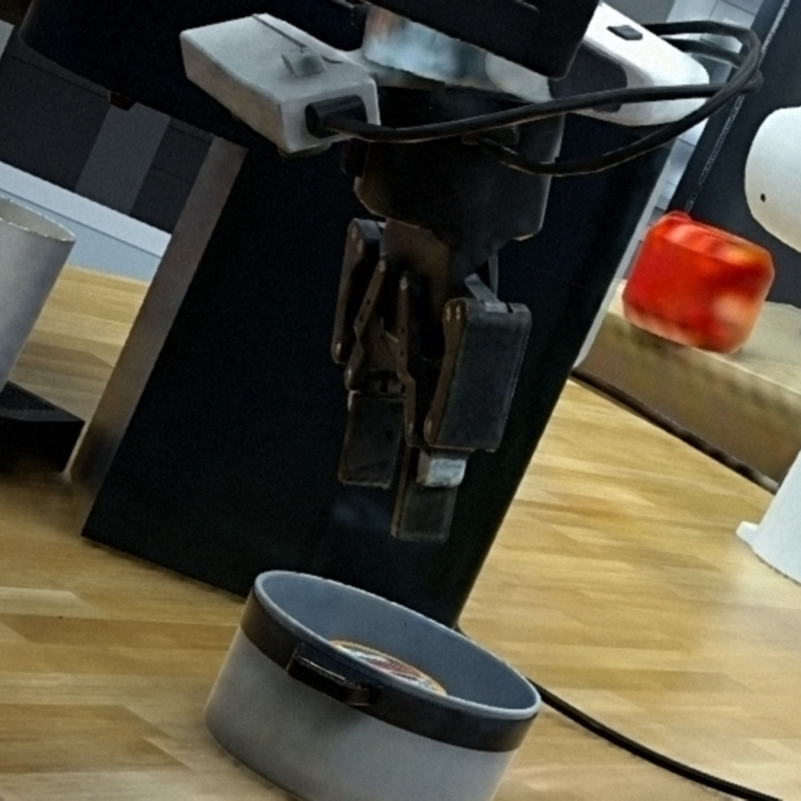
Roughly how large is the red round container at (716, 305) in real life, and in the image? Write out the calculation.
Actual span ≈ 11.9 cm
Opposite edges: (635, 259), (760, 310)
Span in the image = sqrt((760 - 635)^2 + (310 - 259)^2) = 135 px
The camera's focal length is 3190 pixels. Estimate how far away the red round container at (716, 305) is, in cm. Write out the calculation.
Depth = focal length * actual span / span in the image = 3190 * 11.9 / 135 = 281.2 cm
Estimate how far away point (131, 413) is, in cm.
146.0
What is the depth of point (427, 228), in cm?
121.9
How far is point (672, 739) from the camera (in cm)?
160.8
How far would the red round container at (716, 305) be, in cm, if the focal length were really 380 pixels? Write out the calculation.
Depth = focal length * actual span / span in the image = 380 * 11.9 / 135 = 33.5 cm
